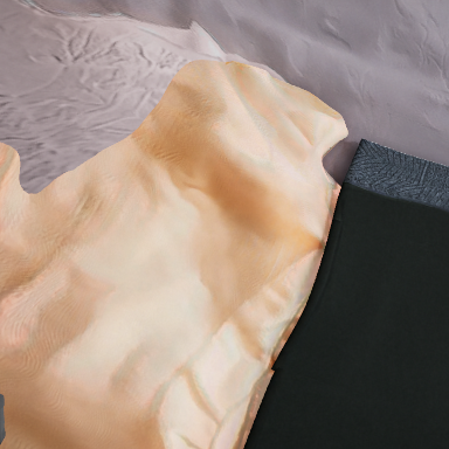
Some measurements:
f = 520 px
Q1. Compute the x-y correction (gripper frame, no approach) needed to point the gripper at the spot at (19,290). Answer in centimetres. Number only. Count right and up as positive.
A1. -14.7, -3.9

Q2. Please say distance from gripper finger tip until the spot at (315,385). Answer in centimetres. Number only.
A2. 25.0

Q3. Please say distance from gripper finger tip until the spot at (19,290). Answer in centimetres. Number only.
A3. 29.1

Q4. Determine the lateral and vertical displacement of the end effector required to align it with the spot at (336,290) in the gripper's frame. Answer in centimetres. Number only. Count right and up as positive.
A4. 7.0, -4.1

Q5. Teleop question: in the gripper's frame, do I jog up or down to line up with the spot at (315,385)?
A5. down

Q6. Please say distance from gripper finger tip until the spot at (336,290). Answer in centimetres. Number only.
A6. 26.7

